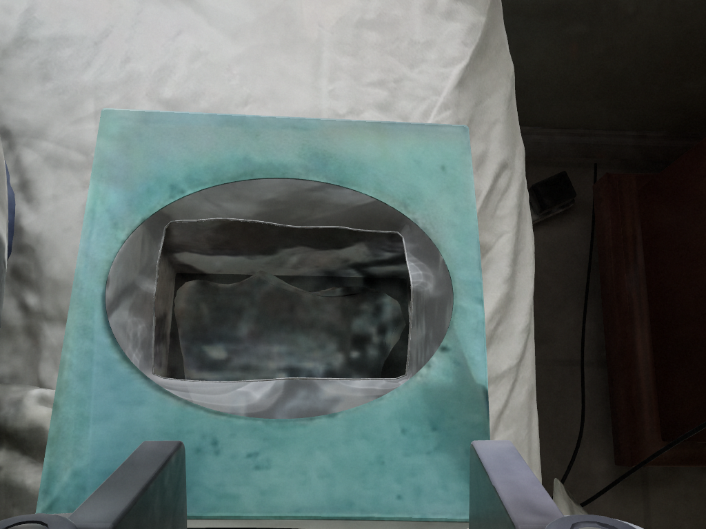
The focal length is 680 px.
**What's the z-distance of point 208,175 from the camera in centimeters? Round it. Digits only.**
19

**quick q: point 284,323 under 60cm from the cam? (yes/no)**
yes

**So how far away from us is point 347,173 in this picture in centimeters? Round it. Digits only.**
20

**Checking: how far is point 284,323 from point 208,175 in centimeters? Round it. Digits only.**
11

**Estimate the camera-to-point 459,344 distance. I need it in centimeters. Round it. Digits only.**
18

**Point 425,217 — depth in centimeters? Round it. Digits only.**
19

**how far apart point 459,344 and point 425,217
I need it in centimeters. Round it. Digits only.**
4

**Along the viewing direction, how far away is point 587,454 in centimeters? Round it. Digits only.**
96

